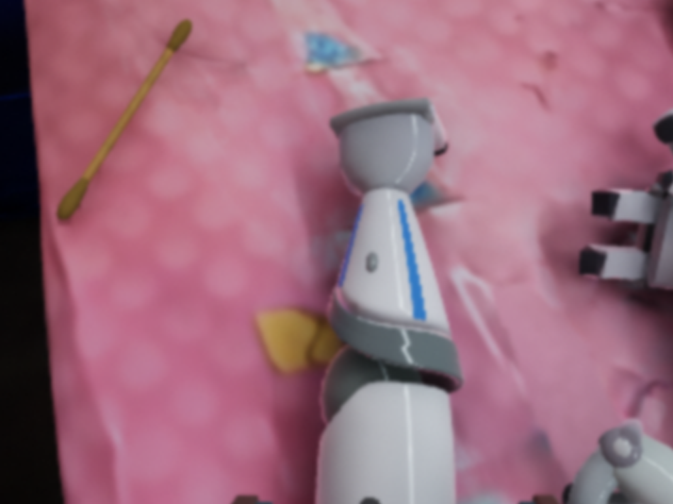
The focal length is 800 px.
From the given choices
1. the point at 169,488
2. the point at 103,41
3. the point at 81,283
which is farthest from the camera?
the point at 103,41

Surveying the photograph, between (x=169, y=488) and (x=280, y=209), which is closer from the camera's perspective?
(x=169, y=488)

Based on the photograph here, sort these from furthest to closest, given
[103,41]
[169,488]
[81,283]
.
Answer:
[103,41] → [81,283] → [169,488]

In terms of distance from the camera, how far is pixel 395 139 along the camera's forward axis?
8.20 inches

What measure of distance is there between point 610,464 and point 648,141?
0.129m

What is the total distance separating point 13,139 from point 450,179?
28.72 inches

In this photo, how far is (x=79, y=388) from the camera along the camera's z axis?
21.1 centimetres

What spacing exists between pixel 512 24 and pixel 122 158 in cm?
13.7

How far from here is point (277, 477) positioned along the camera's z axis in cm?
20.4

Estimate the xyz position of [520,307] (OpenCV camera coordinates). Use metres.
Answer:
(0.053, 0.016, 0.225)

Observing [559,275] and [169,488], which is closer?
[169,488]

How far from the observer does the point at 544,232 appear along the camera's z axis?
9.27 inches

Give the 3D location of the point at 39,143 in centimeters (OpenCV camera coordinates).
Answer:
(-8.8, -3.3, 24.2)

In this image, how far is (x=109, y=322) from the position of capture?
8.61 inches

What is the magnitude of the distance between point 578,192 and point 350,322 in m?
0.097

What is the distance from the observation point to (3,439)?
867 millimetres

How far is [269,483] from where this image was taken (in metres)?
0.203

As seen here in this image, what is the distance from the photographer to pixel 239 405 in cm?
21.1

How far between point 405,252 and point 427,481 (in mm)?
54

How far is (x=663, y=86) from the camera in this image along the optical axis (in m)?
0.260

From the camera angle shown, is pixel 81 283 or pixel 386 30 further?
pixel 386 30

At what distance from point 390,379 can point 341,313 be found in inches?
0.76

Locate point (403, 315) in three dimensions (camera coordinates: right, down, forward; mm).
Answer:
(16, 15, 184)
